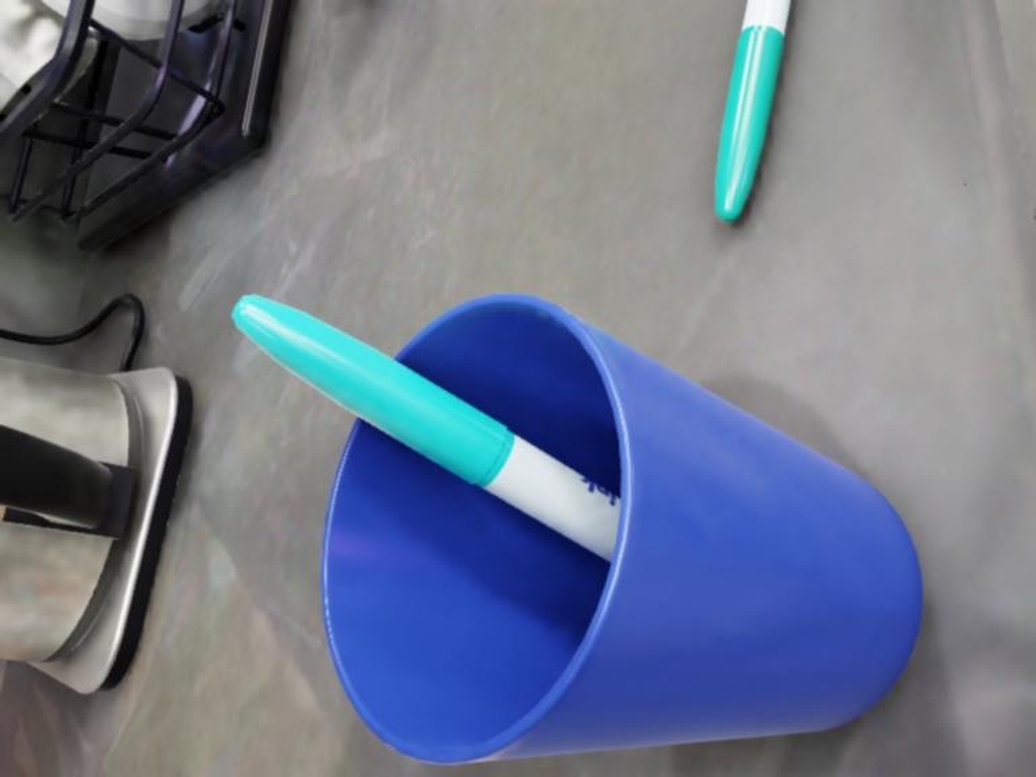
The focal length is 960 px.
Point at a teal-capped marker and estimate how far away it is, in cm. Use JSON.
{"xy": [522, 472], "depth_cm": 17.2}
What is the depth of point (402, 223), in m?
0.39
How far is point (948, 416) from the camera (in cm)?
20.4
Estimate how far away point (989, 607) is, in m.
0.19
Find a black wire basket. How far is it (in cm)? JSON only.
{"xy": [205, 113], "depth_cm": 50.2}
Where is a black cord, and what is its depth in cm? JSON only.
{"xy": [105, 310], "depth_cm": 61.9}
